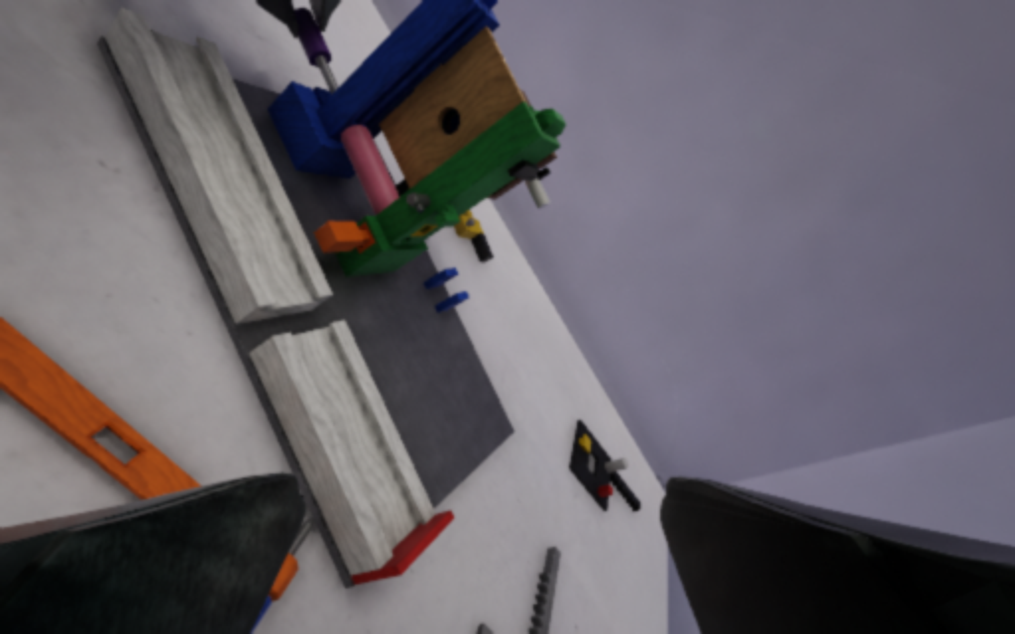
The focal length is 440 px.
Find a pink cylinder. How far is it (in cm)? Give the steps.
Location: (355, 143)
Opposite edges: (351, 127), (387, 205)
Size in the image = sqrt((387 - 351)**2 + (205 - 127)**2) = 86 px
Real size ~ 7.0 cm
Distance from the camera = focal length * real size / size in the image = 440 * 7.0 / 86 = 35.8 cm
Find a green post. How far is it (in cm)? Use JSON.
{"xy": [510, 149], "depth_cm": 29.4}
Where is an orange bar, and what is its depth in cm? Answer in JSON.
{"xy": [20, 379], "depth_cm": 18.5}
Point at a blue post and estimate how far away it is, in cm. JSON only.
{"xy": [375, 96], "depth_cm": 33.5}
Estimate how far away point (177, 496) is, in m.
0.072
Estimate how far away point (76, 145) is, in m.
0.247
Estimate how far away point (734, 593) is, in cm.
7.3
